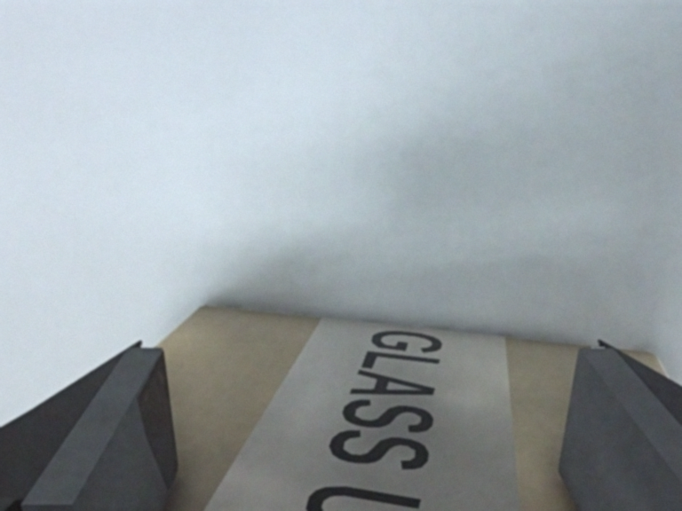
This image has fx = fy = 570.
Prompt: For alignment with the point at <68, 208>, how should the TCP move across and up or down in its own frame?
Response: Left: 9.4 centimetres; up: 1.2 centimetres

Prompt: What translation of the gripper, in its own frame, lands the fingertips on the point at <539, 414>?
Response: Right: 4.0 centimetres; down: 1.6 centimetres; forward: 1.1 centimetres

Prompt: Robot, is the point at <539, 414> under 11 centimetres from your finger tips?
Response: Yes

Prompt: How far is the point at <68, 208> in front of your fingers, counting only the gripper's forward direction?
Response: 8.3 centimetres

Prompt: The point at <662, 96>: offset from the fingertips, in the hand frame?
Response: Right: 7.2 centimetres; up: 5.1 centimetres; forward: 4.5 centimetres

